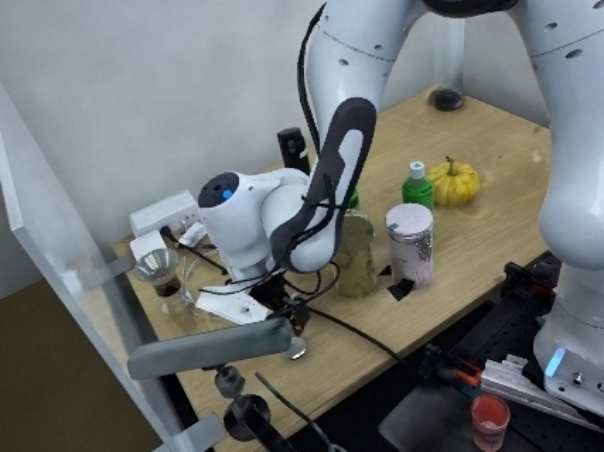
Is the distance from the camera to the red cup at x=492, y=430 smaller than the distance from the camera to the white box at x=157, y=211?

yes

Pick the nearer of the clear container at x=177, y=322 and the spot at x=593, y=415.

the spot at x=593, y=415

How far off is the spot at x=558, y=427 from whoever took this picture in centimeters?

~78.4cm

